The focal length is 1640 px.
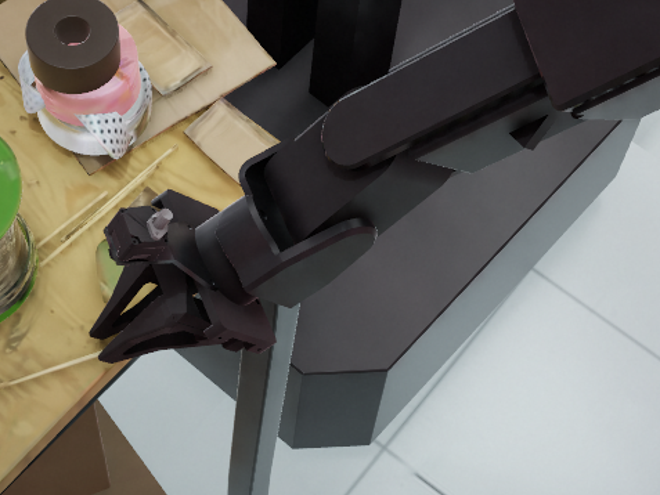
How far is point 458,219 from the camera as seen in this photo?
1762mm

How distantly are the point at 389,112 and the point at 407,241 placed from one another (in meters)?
0.837

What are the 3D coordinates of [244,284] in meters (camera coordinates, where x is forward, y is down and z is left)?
(0.967, 0.022, 0.051)

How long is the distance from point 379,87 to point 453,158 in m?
0.057

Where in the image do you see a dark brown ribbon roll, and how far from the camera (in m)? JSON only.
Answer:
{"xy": [76, 71], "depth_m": 1.046}

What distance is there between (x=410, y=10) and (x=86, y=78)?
0.885 metres

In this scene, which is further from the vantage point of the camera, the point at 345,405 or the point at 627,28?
the point at 345,405

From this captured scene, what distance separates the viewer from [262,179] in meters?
1.001

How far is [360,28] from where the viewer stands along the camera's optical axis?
1.675 m

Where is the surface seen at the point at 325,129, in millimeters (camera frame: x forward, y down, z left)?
(939, -68, 2)

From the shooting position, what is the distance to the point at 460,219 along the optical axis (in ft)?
5.780

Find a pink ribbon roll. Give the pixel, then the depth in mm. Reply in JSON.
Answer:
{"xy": [104, 100], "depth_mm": 1076}

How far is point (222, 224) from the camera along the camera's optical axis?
0.975m

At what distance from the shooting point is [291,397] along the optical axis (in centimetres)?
173.3

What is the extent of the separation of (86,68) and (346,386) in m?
0.723

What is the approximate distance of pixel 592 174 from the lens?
190.7cm

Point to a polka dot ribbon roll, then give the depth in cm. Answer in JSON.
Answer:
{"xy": [96, 129], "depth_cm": 108.6}

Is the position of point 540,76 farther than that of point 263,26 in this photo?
No

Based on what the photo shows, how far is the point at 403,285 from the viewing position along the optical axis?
5.640 feet

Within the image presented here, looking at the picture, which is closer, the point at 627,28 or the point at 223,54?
the point at 627,28
